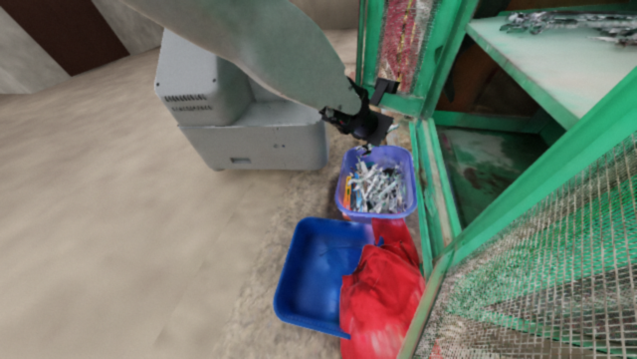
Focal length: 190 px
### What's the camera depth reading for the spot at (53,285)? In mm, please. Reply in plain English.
From where the picture was taken, the spot at (53,285) is about 567 mm away.

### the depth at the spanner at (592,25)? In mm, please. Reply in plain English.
Measured from the camera, the spanner at (592,25) is 335 mm away.

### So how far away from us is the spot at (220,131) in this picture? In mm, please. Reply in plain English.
From the viewpoint of this photo, the spot at (220,131) is 599 mm away.

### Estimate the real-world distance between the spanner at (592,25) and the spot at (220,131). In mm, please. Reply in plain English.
The Euclidean distance from the spanner at (592,25) to the spot at (220,131) measures 851 mm.

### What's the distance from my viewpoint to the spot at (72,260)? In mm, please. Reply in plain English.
The spot at (72,260) is at a depth of 617 mm.

